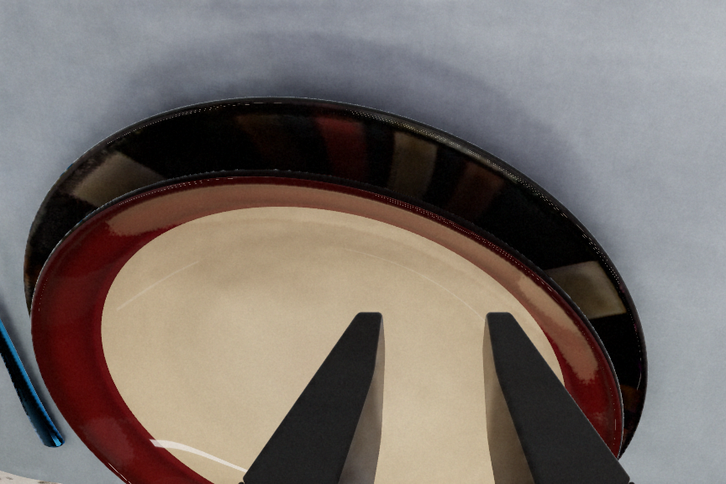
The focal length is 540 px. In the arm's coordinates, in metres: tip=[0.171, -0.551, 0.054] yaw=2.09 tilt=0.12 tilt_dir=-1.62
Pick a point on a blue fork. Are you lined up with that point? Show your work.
Blue fork: pixel (45, 431)
Going straight down, the gripper lands at: (456, 163)
Error right in the image ~ -0.209 m
Error up in the image ~ -0.174 m
Image right, in the arm's axes = (cos(yaw), sin(yaw)) = (cos(2.09), sin(2.09)) = (-0.496, 0.868)
Image up, in the arm's axes = (-sin(yaw), cos(yaw)) = (-0.868, -0.496)
Move = error right * image right + error up * image up = -0.209 * (-0.496, 0.868) + (-0.174) * (-0.868, -0.496) = (0.255, -0.095) m
Goal = tip + move = (0.171, -0.551) + (0.255, -0.095) = (0.426, -0.646) m
Distance to move = sqrt(0.255**2 + (-0.095)**2) = 0.272 m
Lined up (within 0.02 m)? 0.272 >= 0.02, so no
